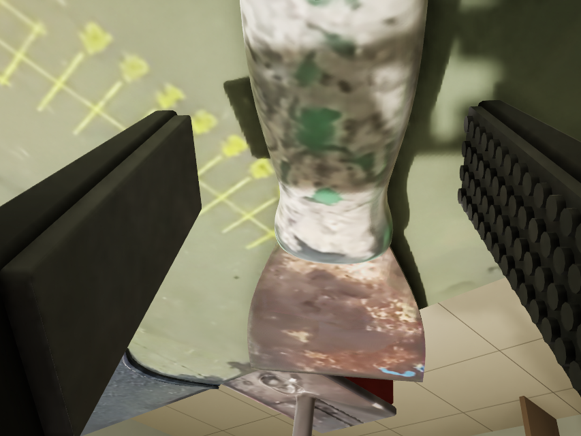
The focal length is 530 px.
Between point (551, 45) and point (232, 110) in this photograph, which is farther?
point (232, 110)

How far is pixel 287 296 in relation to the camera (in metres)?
0.17

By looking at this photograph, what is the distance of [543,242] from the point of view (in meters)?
0.06

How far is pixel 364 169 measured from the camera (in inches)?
4.25

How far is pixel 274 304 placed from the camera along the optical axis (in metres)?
0.18

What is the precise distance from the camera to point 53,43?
11.9cm

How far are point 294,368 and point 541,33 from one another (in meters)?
0.16

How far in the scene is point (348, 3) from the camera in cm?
7.9

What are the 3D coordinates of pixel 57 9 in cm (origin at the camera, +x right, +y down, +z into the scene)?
(-4.9, -4.4, 11.3)

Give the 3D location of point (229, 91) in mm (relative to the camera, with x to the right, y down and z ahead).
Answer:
(-14, -29, 123)

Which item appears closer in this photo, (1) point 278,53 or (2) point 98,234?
(2) point 98,234

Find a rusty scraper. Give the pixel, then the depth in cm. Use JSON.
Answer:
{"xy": [349, 67], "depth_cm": 8.8}

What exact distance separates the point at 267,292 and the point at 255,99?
84 millimetres

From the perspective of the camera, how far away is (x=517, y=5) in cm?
10.0

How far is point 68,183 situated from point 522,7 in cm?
8.7

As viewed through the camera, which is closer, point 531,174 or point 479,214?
point 531,174

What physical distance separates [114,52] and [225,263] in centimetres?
7.8

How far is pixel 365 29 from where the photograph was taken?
0.08 meters
